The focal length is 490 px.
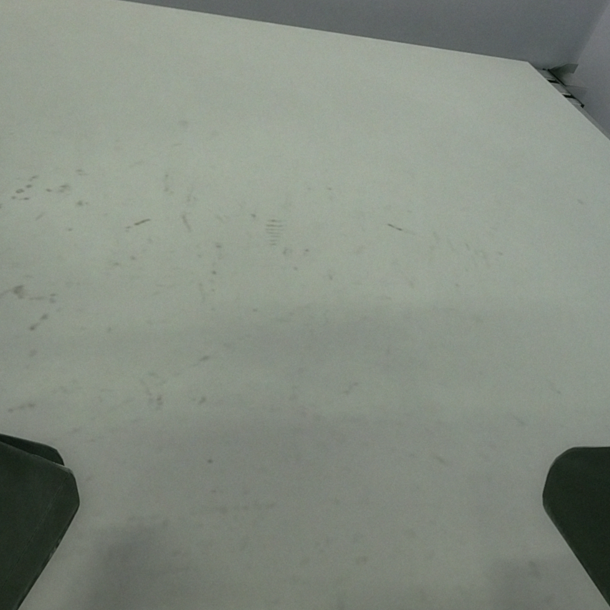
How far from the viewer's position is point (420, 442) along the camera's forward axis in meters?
0.143

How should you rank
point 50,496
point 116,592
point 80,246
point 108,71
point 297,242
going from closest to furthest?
point 50,496
point 116,592
point 80,246
point 297,242
point 108,71

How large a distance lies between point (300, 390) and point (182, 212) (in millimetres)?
93

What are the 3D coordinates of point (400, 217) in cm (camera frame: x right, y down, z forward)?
(4.3, -4.0, 22.1)

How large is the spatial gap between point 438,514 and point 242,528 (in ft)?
0.168

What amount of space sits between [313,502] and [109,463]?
0.052 meters

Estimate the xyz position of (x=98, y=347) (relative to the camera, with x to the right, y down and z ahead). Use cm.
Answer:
(-6.2, 1.3, 14.7)

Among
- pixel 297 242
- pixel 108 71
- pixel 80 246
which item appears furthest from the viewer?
pixel 108 71

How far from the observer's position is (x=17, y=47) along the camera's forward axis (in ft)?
0.894

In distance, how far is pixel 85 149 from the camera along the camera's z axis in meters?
0.216

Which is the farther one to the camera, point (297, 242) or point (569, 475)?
point (297, 242)

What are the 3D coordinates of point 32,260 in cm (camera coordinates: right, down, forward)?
(-9.2, -1.5, 16.6)

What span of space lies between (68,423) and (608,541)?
12.2cm

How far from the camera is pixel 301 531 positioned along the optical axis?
120 mm

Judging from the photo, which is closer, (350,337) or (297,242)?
(350,337)

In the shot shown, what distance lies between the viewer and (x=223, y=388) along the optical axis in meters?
0.144

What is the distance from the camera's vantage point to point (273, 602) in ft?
0.357

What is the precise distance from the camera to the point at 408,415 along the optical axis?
0.488ft

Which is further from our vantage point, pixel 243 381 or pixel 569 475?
pixel 243 381

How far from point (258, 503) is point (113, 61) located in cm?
26.4

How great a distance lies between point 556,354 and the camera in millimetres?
177

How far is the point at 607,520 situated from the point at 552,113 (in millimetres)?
339

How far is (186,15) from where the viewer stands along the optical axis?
0.351 m
